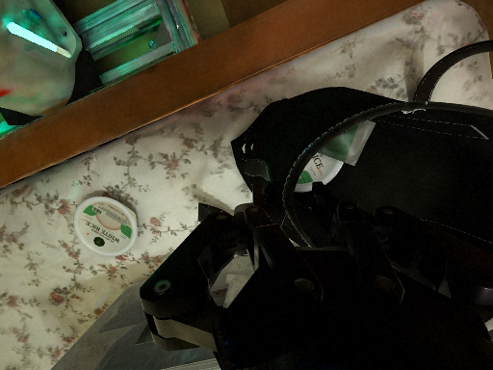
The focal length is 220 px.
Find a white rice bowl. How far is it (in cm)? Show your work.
Pixel: (101, 235)
Edge pixels: (74, 226), (136, 226)
Size in pixels = 136 - 74 = 62 px
Physical size ≈ 13.4 cm
Depth = focal length · physical size / size in pixels = 220 · 13.4 / 62 = 47.5 cm
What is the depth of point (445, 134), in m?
0.239
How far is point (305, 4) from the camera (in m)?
0.277
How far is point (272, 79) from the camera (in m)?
0.409
